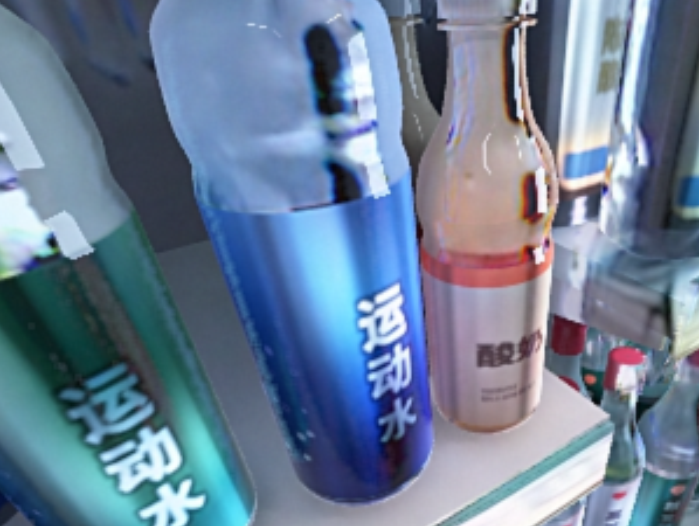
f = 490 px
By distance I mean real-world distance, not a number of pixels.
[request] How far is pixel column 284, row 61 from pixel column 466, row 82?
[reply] The real-world distance between pixel column 284, row 61 and pixel column 466, row 82 is approximately 2.7 in.
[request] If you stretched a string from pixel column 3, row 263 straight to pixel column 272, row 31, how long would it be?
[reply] distance from pixel column 3, row 263 to pixel column 272, row 31 is roughly 3.0 in
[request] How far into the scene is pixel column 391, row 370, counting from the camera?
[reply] The camera is separated from pixel column 391, row 370 by 6.5 in.
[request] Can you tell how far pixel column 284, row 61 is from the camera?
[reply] The image puts pixel column 284, row 61 at a depth of 4.9 in.
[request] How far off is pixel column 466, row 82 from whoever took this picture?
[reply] In camera coordinates, pixel column 466, row 82 has a depth of 6.5 in.
